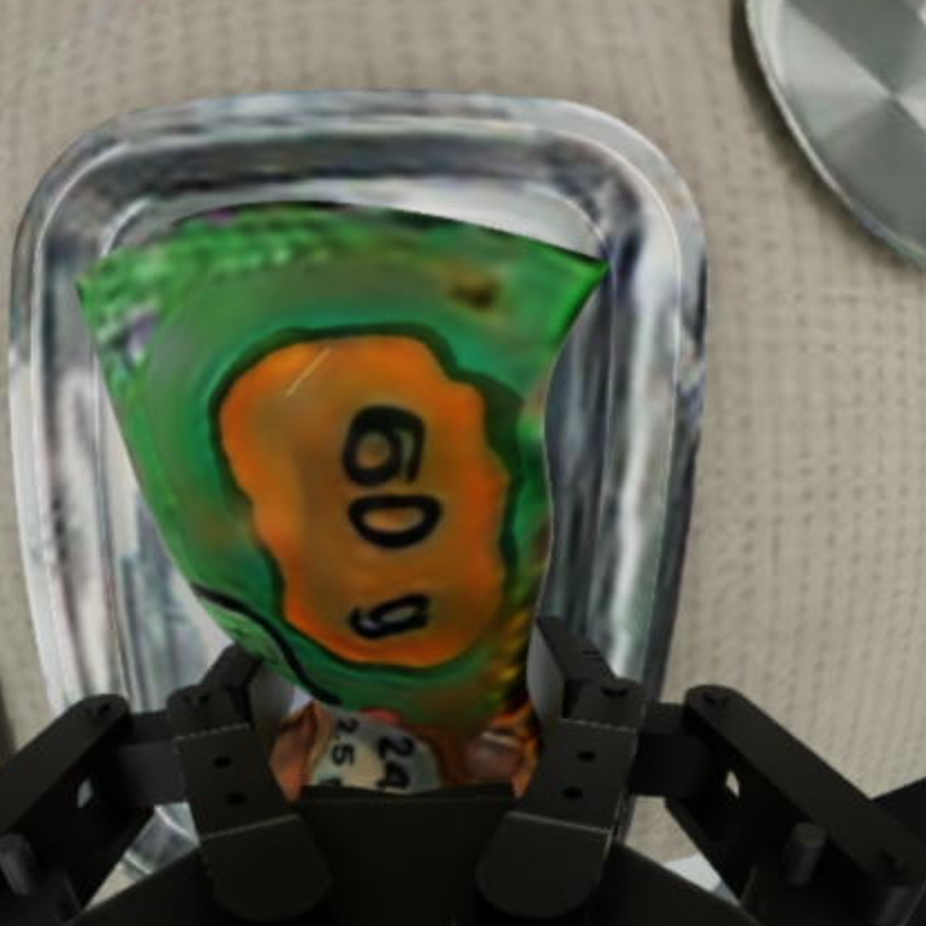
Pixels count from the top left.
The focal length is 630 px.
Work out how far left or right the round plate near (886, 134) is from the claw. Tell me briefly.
Roughly 16.8 centimeters to the right for the round plate.

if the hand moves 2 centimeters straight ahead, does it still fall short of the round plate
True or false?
True

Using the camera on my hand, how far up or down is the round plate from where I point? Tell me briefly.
A correction of 16.9 centimeters up.

